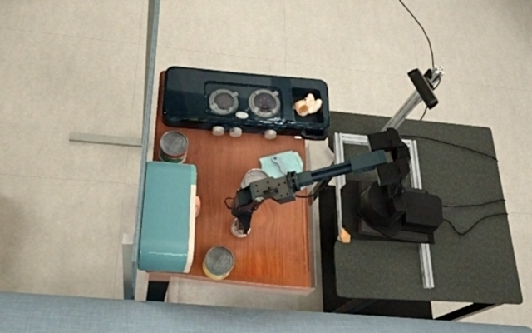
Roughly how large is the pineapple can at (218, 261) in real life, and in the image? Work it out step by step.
True size ~ 7.3 cm
Edge pixels: (213, 278), (224, 246)
Apparent size = sqrt((224 - 213)**2 + (278 - 246)**2) = 34 px
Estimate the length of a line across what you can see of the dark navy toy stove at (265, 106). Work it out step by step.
True size ~ 42.7 cm
Edge pixels: (162, 97), (329, 112)
Apparent size = sqrt((329 - 162)**2 + (112 - 97)**2) = 168 px
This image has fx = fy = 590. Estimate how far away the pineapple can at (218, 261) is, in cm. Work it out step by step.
Depth = focal length * true size / apparent size = 590 * 7.3 / 34 = 126.7 cm
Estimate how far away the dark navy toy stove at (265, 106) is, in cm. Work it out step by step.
Depth = focal length * true size / apparent size = 590 * 42.7 / 168 = 150.0 cm
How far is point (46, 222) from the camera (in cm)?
198.2
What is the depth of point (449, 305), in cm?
216.6
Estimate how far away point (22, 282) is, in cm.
188.9
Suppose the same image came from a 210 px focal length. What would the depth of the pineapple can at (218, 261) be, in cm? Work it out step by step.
Depth = focal length * true size / apparent size = 210 * 7.3 / 34 = 45.1 cm
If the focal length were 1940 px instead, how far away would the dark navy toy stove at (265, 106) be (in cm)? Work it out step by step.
Depth = focal length * true size / apparent size = 1940 * 42.7 / 168 = 493.1 cm
